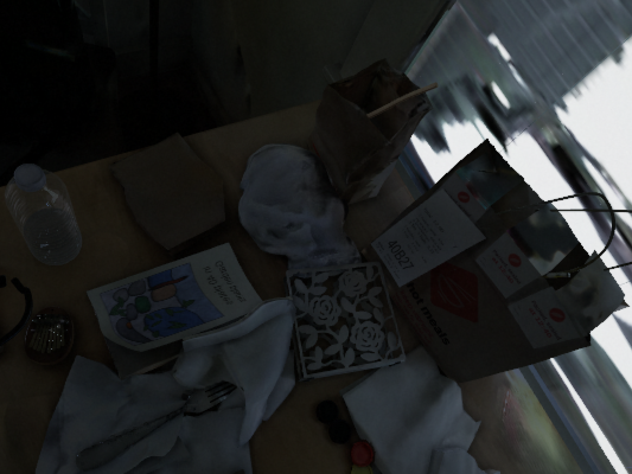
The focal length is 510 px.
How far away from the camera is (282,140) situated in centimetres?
87.5

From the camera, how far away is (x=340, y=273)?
803mm

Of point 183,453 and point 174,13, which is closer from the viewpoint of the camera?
point 183,453

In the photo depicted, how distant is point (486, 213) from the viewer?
1.934ft

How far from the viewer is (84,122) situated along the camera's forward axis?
1.004 meters

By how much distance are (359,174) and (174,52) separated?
3.859 ft

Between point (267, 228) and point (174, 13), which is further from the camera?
point (174, 13)

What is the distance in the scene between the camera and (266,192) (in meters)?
0.755

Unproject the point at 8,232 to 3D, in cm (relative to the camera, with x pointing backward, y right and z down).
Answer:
(-68.6, -41.0, -0.6)

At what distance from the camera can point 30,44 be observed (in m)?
0.895

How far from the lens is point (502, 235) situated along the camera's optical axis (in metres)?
0.585

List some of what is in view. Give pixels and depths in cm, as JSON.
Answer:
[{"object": "flat brown paper bag", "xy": [158, 185], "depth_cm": 75.2}, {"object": "patterned white box", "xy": [311, 328], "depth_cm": 71.5}, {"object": "white cloth", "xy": [302, 224], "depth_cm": 76.1}, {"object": "white napkin", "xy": [254, 366], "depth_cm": 65.4}]

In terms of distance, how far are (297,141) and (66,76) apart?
1.467 ft

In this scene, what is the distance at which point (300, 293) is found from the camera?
0.769 m

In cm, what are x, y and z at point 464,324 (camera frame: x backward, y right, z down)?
(-70.0, 20.5, 12.1)

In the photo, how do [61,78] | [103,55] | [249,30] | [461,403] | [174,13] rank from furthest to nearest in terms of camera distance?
[174,13]
[249,30]
[103,55]
[61,78]
[461,403]

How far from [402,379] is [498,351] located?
0.517 feet

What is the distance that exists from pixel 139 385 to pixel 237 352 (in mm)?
126
